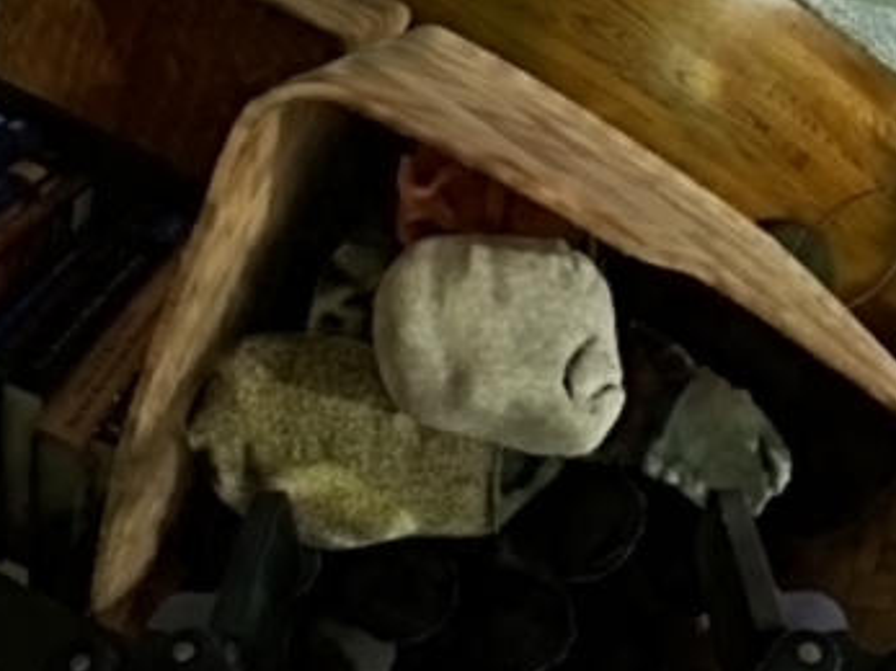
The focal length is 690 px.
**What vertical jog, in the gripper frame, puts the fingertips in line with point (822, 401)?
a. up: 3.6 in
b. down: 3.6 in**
b

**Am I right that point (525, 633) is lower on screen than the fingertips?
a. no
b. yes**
b

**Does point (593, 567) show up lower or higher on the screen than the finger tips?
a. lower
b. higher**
a

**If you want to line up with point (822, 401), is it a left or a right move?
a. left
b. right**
b

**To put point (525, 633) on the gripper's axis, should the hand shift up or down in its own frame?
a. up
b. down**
b

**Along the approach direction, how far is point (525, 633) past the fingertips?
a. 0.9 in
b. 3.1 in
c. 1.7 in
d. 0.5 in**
b

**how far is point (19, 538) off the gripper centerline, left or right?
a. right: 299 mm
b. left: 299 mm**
b

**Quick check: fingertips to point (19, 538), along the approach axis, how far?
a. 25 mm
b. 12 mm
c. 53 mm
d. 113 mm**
d

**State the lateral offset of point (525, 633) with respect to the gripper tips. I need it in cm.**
right: 1.2 cm

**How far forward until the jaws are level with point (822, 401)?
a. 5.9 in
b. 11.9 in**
a

